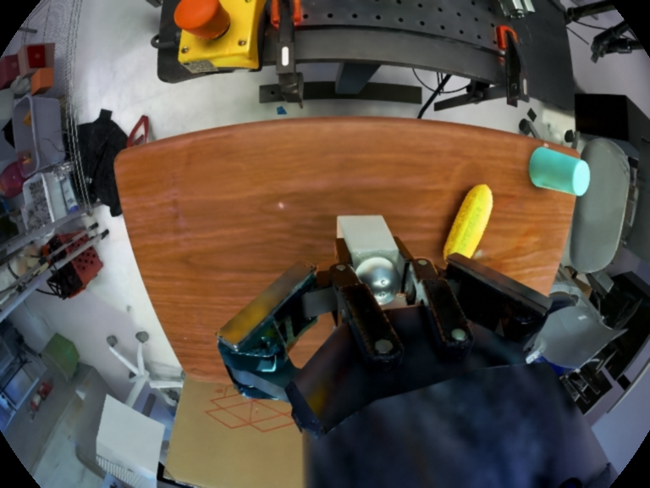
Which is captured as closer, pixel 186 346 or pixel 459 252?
pixel 459 252

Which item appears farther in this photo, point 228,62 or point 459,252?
point 459,252

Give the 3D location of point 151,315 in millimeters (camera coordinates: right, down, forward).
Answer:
(-993, 410, 1211)

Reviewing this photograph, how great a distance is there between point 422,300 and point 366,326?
0.036 metres

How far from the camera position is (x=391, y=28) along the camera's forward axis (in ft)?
0.658

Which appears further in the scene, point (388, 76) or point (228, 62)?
point (388, 76)

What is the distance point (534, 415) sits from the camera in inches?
1.03

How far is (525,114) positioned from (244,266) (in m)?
1.369

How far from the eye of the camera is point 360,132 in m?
0.214

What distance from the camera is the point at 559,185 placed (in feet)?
0.627

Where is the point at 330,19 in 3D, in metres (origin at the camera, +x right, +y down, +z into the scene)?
(0.006, -0.232, 0.195)

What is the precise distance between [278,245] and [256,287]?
5.7 centimetres

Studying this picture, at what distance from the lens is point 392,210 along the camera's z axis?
9.60 inches

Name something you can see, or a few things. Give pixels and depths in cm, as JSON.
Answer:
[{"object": "turquoise cup", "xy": [568, 179], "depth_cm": 17.3}, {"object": "grey metal rod", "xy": [41, 278], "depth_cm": 55.6}]

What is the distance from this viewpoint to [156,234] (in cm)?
24.1

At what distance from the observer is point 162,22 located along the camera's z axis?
0.184 m

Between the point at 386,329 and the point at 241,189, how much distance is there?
0.644 ft

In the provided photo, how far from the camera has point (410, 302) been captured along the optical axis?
13.1cm
